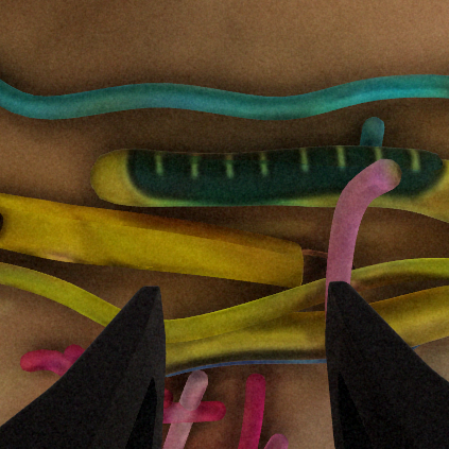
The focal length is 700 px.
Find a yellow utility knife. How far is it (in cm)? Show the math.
Position in the image: (51, 226)
Edges: (112, 266), (121, 211)
Apparent size = sqrt((121 - 112)^2 + (266 - 211)^2) = 56 px
Actual size ≈ 1.6 cm
Depth = focal length * actual size / apparent size = 700 * 1.6 / 56 = 20.0 cm
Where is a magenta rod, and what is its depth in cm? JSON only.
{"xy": [255, 403], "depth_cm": 22.7}
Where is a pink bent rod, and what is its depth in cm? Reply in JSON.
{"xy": [338, 255], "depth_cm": 17.8}
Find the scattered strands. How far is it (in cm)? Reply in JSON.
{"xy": [194, 409], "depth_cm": 22.7}
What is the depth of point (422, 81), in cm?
18.8
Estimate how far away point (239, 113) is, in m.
0.18
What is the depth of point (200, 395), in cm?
22.4
